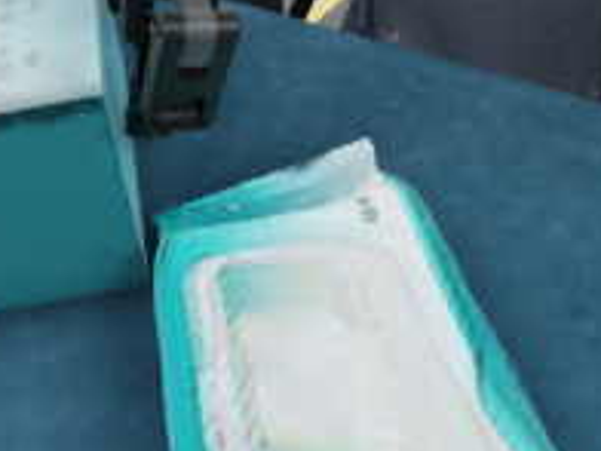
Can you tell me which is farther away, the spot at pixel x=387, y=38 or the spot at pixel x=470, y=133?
the spot at pixel x=387, y=38
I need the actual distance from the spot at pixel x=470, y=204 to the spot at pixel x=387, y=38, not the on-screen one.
around 0.324 metres
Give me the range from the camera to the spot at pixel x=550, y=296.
around 0.291 metres
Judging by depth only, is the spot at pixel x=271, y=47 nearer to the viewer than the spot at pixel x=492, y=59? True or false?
true
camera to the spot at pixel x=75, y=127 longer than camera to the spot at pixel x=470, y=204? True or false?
false
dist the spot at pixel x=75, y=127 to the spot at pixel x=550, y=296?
around 0.177 metres
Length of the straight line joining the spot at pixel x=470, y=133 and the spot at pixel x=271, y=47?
around 0.118 metres
